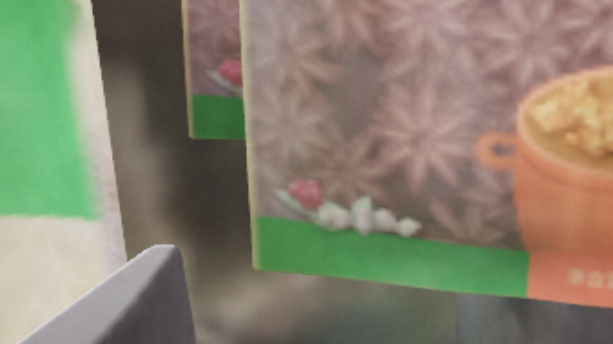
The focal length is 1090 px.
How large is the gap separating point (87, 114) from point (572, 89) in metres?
0.099

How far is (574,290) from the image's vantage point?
24.0 centimetres

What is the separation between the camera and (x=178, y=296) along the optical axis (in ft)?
0.368

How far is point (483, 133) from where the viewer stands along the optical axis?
22.0cm

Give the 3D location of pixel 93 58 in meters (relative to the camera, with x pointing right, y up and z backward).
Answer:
(-0.029, 0.016, -0.154)

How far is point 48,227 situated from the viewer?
0.165 meters

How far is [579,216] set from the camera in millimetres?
225

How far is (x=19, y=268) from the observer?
0.167 meters

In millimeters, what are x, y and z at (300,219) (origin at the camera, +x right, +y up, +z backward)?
(-1, -11, -250)

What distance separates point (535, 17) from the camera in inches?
8.16

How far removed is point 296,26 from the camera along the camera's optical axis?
227 mm

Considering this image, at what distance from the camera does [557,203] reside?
8.80 inches

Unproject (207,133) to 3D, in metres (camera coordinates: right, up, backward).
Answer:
(-0.028, 0.011, -0.317)
